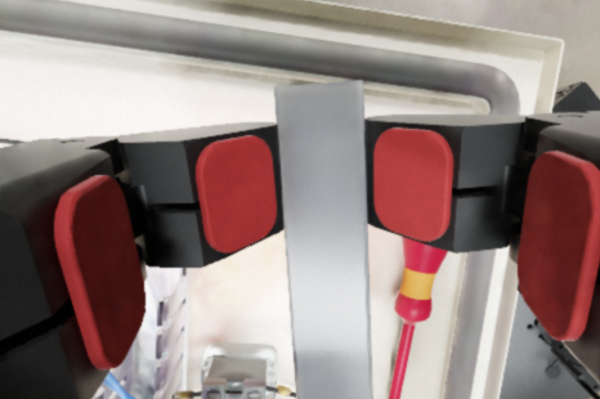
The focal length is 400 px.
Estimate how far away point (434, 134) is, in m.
0.114
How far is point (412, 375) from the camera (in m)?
0.239
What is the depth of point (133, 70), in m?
0.196
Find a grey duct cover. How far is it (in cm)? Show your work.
Location: (335, 259)
Edge pixels: (289, 304), (369, 298)
Size in the image = sqrt((369 - 289)^2 + (304 - 298)^2) = 80 px
Actual size ≈ 3.0 cm
Distance from the camera = focal length * actual size / size in the image = 400 * 3.0 / 80 = 15.0 cm
